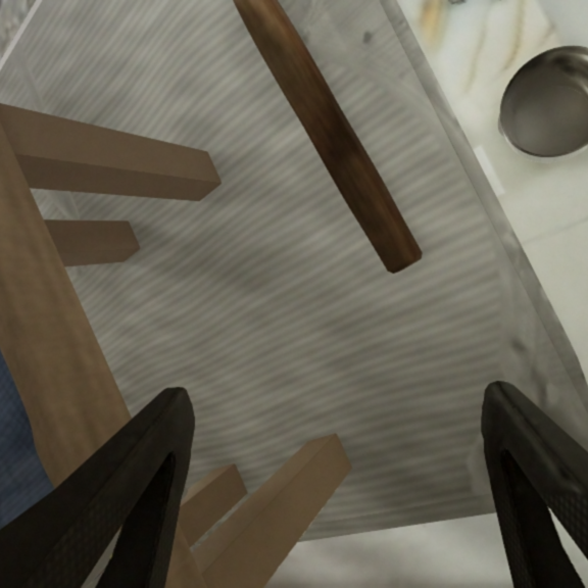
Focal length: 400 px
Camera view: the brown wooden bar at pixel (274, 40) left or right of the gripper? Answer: Measured against the claw, the brown wooden bar lies left.
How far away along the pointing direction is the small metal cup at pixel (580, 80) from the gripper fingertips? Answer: Looking down the gripper's axis, the fingertips are behind the small metal cup by 9.3 inches.
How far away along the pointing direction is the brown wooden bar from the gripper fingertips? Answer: Along the tool axis, the brown wooden bar sits beyond the tool tip by 13.2 inches.
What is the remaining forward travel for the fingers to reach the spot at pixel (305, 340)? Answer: The fingertips would come level with the spot at pixel (305, 340) after a forward move of 9.1 inches.
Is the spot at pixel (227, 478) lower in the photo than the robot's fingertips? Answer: Yes.
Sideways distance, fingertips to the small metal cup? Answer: The arm's lateral step to align the jaws with the small metal cup is 6.6 inches to the right.
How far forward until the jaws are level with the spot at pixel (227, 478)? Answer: The fingertips would come level with the spot at pixel (227, 478) after a forward move of 6.7 inches.
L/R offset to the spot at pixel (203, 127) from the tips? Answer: The TCP must translate sideways to align with the spot at pixel (203, 127), by 5.4 inches to the left.
